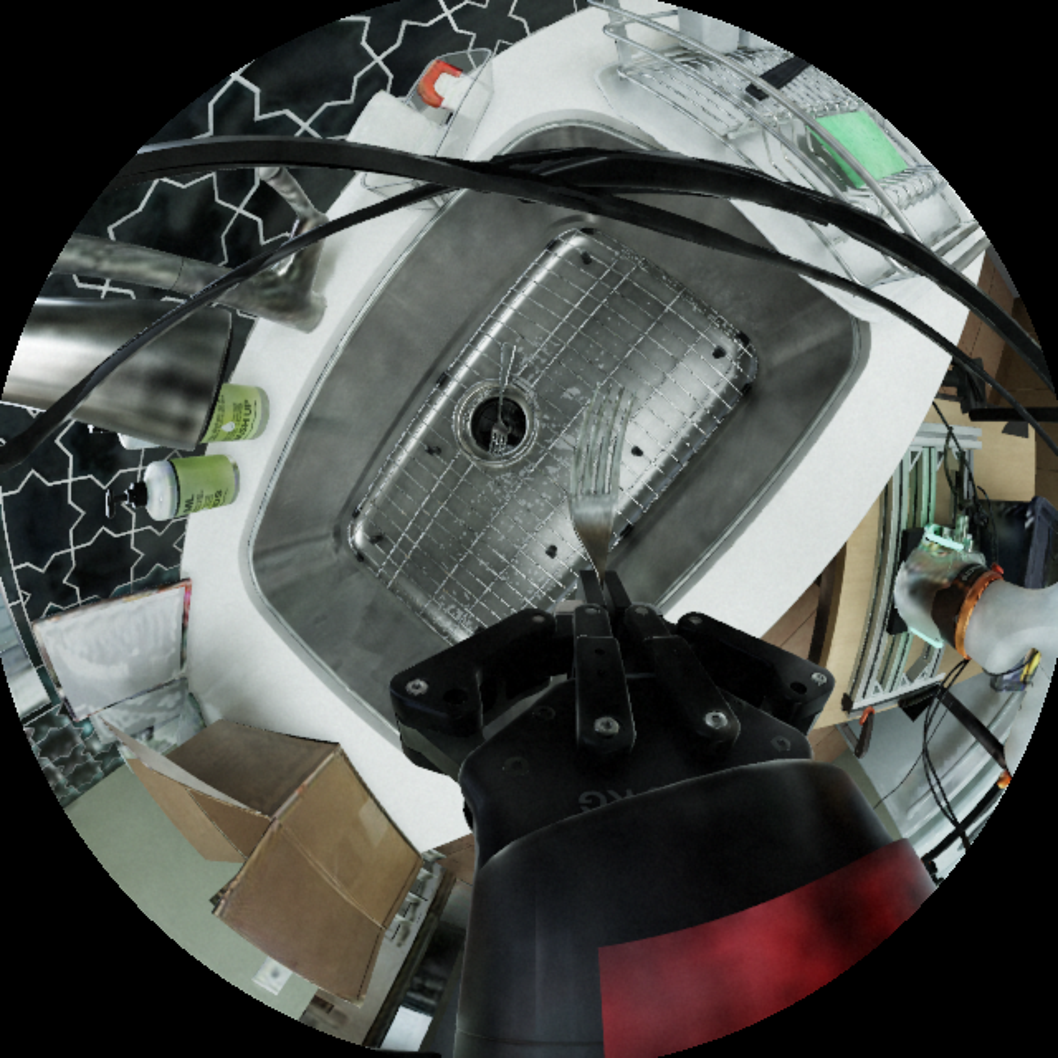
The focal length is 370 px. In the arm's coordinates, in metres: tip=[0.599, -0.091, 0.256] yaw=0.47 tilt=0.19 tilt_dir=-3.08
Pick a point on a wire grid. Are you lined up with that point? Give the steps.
Wire grid: pixel (629, 529)
Going straight down, the gripper lands at: (601, 496)
Gap right in the image ≈ 0.042 m
Gap up in the image ≈ -0.043 m
Image right, in the arm's axes = (cos(yaw), sin(yaw)) = (cos(0.47), sin(0.47)) = (0.892, 0.453)
Image up, in the arm's axes = (-sin(yaw), cos(yaw)) = (-0.453, 0.892)
Move = gap right * image right + gap up * image up = 0.042 * (0.892, 0.453) + (-0.043) * (-0.453, 0.892) = (0.057, -0.019) m
Target = tip + move = (0.599, -0.091) + (0.057, -0.019) = (0.656, -0.110) m
Distance to move = sqrt(0.057^2 + (-0.019)^2) = 0.060 m
Lined up (within 0.02 m)? 0.060 >= 0.02, so no
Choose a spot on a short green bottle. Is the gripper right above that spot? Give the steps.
Short green bottle: pixel (174, 495)
Going straight down, the gripper lands at: (601, 496)
Gap right in the image ≈ -0.426 m
Gap up in the image ≈ 0.018 m
Image right, in the arm's axes = (cos(yaw), sin(yaw)) = (cos(0.47), sin(0.47)) = (0.892, 0.453)
Image up, in the arm's axes = (-sin(yaw), cos(yaw)) = (-0.453, 0.892)
Move = gap right * image right + gap up * image up = -0.426 * (0.892, 0.453) + 0.018 * (-0.453, 0.892) = (-0.388, -0.177) m
Target = tip + move = (0.599, -0.091) + (-0.388, -0.177) = (0.211, -0.268) m
Distance to move = sqrt((-0.388)^2 + (-0.177)^2) = 0.426 m
Lined up (within 0.02 m)? 0.426 >= 0.02, so no
